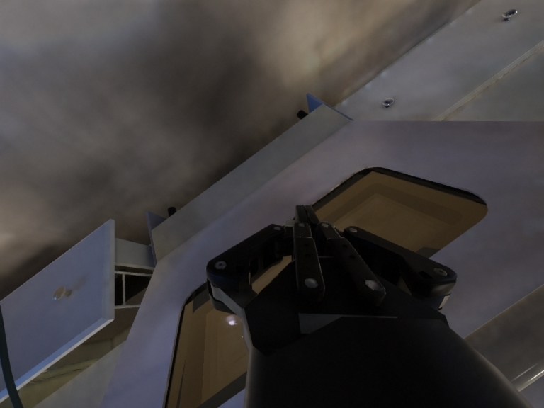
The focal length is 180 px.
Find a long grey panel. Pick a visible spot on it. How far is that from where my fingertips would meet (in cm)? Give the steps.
Where the fingertips would meet: pixel (304, 214), depth ≈ 17.4 cm
Long grey panel: pixel (163, 239), depth ≈ 55.8 cm
Ahead = object depth - fingertip depth = 55.8 - 17.4 = 38.4 cm
Right of the fingertips ≈ -37.6 cm
Down from the fingertips ≈ 10.4 cm
Distance = √(ahead² + right² + down²) = √(38.4² + (-37.6)² + 10.4²) = 54.7 cm
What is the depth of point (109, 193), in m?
0.58
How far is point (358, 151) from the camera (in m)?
0.39
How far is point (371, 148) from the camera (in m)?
0.37
